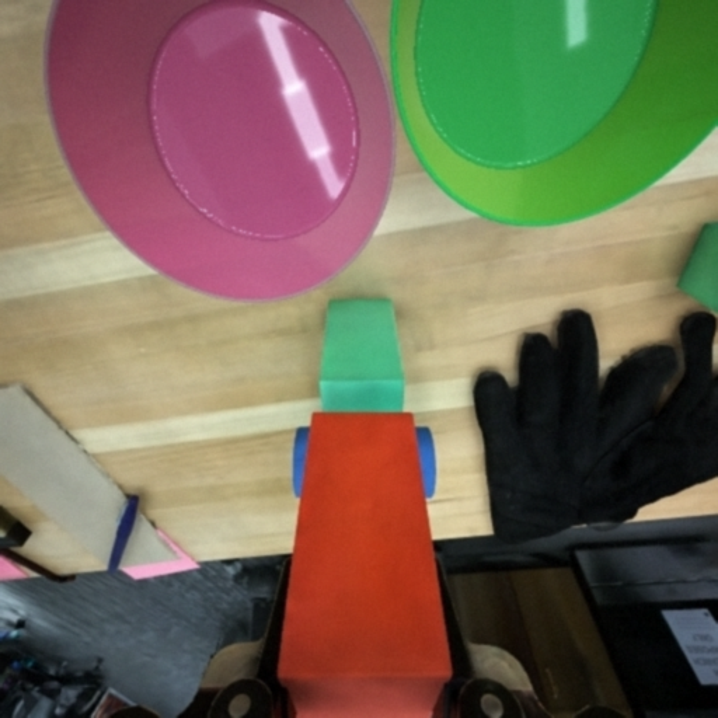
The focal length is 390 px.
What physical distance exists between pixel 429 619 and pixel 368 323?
139 millimetres

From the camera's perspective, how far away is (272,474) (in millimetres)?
319

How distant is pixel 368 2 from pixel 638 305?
208mm

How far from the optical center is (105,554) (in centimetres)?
38.6

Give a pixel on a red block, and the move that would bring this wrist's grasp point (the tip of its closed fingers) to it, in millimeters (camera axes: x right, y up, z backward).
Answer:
(372, 659), offset (2, 6, 40)

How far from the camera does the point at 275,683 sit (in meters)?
0.08

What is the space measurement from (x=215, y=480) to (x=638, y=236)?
0.34 metres

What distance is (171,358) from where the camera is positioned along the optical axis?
0.25 m

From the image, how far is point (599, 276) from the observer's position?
0.716 feet

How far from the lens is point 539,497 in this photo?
12.63 inches

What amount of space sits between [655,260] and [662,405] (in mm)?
120

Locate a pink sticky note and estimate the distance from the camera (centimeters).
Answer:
(185, 564), 40.1 centimeters

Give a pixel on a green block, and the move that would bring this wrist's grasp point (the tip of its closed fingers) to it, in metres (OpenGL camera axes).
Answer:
[348, 358], offset (-0.006, 0.069, -0.057)

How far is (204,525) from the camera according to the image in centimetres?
36.2

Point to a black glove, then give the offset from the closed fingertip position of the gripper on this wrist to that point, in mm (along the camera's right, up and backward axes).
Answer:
(543,448), offset (132, 4, -161)

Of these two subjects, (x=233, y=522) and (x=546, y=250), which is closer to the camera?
(x=546, y=250)

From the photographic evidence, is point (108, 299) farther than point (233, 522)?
No

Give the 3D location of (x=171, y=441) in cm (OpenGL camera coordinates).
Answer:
(-14.3, -6.2, -29.6)

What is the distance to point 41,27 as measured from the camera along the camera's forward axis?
155 mm

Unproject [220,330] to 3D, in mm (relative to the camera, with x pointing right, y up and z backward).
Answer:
(-85, 18, -238)

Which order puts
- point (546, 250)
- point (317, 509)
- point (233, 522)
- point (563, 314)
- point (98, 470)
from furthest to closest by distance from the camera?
point (233, 522) → point (98, 470) → point (563, 314) → point (546, 250) → point (317, 509)
